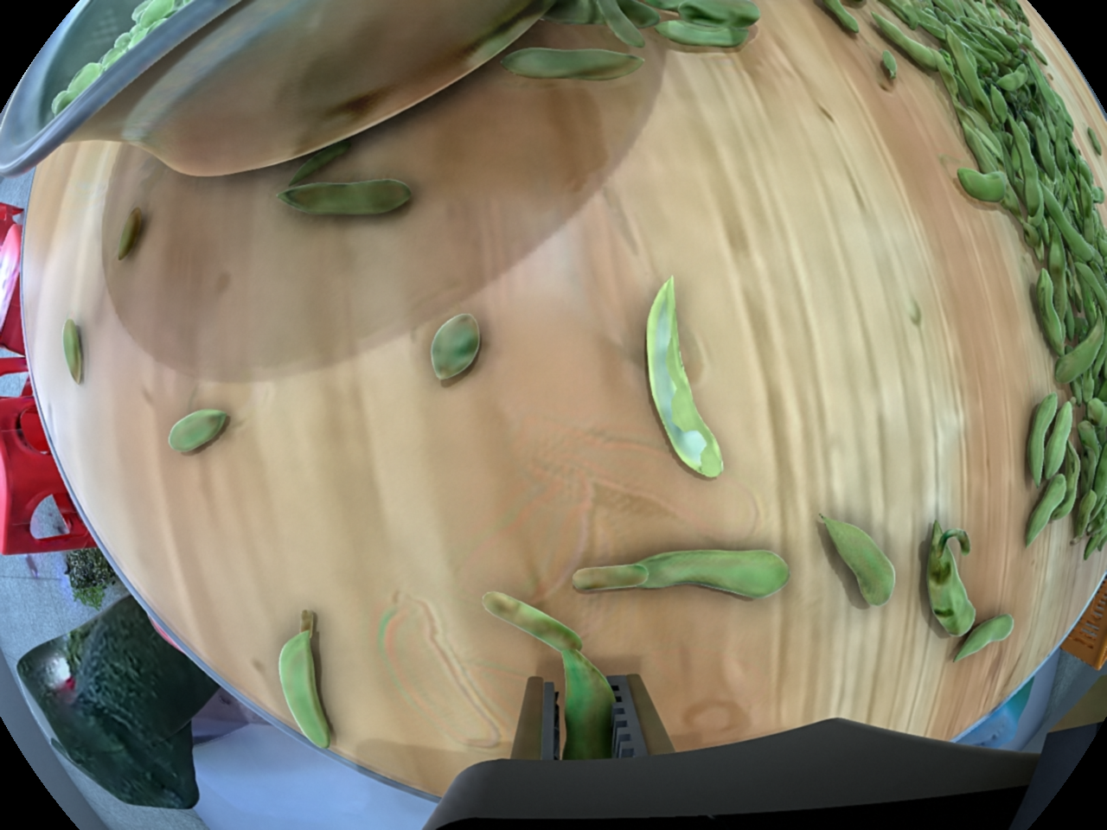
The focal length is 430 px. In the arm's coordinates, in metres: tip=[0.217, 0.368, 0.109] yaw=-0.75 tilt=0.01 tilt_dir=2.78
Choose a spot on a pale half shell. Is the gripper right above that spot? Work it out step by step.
Pale half shell: at (674, 410)
Where the gripper would land: (578, 664)
Gap right in the image ≈ 0.023 m
Gap up in the image ≈ 0.068 m
Image right, in the arm's axes = (cos(yaw), sin(yaw)) = (cos(-0.75), sin(-0.75)) = (0.732, -0.682)
Image up, in the arm's axes = (-sin(yaw), cos(yaw)) = (0.682, 0.732)
Move = gap right × image right + gap up × image up = 0.023 × (0.732, -0.682) + 0.068 × (0.682, 0.732) = (0.063, 0.034) m
Target = tip + move = (0.217, 0.368) + (0.063, 0.034) = (0.280, 0.402) m
Length of the move = √(0.063² + 0.034²) = 0.072 m
Lined up (within 0.02 m)? 0.072 ≥ 0.02, so no
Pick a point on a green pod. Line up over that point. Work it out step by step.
Green pod: at (940, 593)
Where the gripper would land: (578, 664)
Gap right in the image ≈ 0.121 m
Gap up in the image ≈ 0.008 m
Image right, in the arm's axes = (cos(yaw), sin(yaw)) = (cos(-0.75), sin(-0.75)) = (0.732, -0.682)
Image up, in the arm's axes = (-sin(yaw), cos(yaw)) = (0.682, 0.732)
Move = gap right × image right + gap up × image up = 0.121 × (0.732, -0.682) + 0.008 × (0.682, 0.732) = (0.094, -0.077) m
Target = tip + move = (0.217, 0.368) + (0.094, -0.077) = (0.311, 0.291) m
Length of the move = √(0.094² + (-0.077)²) = 0.122 m
Already lined up (within 0.02 m)? 0.122 ≥ 0.02, so no
